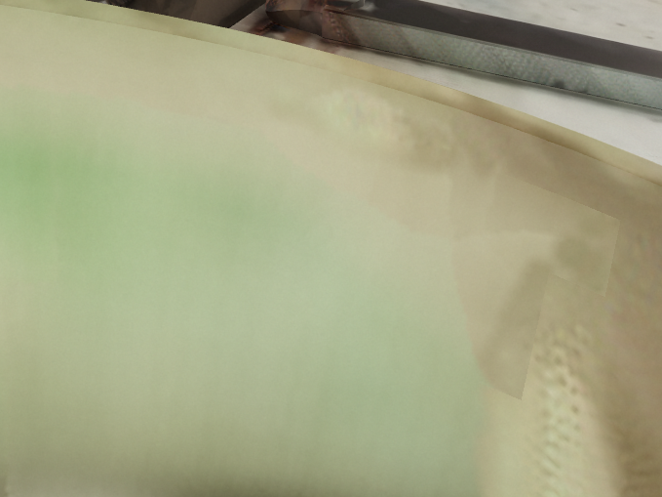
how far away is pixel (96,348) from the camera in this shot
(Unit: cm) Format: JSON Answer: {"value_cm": 22.2}
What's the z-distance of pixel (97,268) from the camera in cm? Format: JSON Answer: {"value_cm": 21.8}
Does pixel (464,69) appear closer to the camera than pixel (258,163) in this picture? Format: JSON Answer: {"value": false}
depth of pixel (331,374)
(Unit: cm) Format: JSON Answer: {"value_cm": 22.6}
